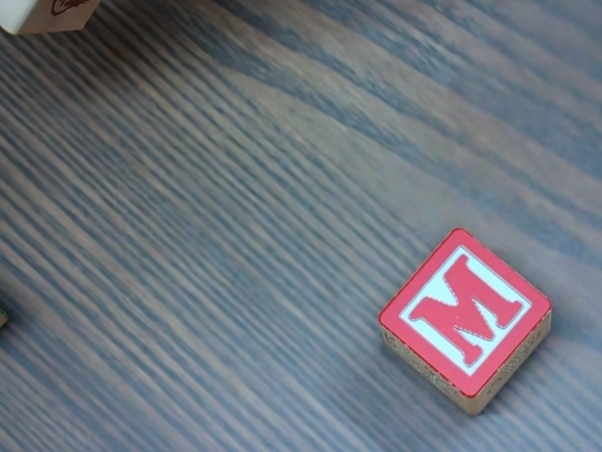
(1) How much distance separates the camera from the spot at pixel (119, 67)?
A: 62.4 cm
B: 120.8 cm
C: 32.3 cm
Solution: A
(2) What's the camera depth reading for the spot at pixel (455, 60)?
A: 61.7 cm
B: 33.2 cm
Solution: A
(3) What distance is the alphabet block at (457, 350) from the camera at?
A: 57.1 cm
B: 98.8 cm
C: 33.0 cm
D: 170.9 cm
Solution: A
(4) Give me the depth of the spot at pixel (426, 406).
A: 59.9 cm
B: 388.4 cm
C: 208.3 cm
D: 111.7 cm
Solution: A
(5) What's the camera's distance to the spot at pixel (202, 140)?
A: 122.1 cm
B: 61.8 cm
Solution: B
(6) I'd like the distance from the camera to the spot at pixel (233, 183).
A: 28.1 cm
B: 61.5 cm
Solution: B
